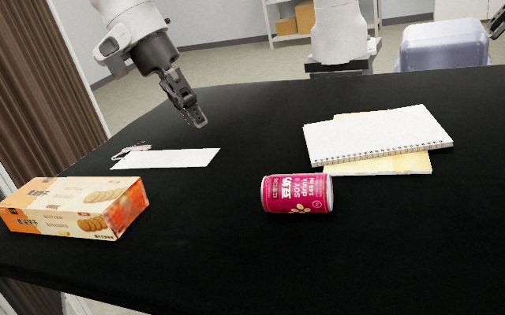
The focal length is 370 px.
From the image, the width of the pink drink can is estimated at 0.05 meters.
